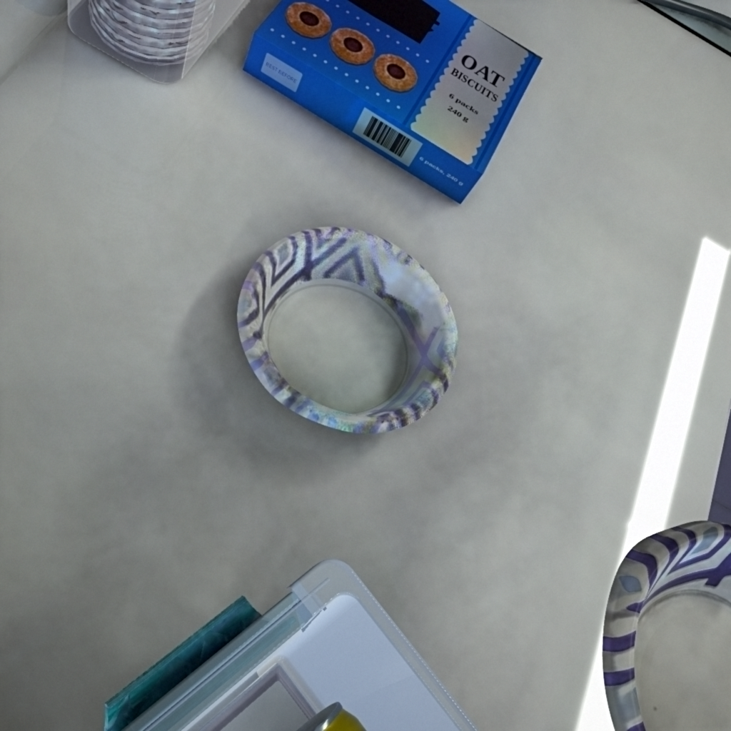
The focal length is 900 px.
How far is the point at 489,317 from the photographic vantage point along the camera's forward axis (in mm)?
669

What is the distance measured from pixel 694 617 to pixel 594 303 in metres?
0.328

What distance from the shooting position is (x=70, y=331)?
0.559 metres

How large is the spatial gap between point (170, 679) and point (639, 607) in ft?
0.685

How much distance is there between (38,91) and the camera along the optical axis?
62.4 centimetres

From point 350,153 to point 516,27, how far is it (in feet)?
0.796

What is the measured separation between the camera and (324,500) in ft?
1.857

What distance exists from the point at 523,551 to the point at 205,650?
10.04 inches

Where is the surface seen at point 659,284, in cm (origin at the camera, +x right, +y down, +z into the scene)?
(24.2, -6.7, 74.0)

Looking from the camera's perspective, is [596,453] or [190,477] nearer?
[190,477]

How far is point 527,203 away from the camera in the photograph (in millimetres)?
730

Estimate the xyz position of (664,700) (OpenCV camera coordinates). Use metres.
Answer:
(0.134, 0.150, 0.404)

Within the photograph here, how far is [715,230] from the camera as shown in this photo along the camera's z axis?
0.790 metres

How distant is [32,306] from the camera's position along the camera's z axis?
0.557 metres

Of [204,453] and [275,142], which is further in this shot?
[275,142]

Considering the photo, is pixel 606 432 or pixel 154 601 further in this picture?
pixel 606 432

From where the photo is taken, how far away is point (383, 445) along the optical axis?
596mm
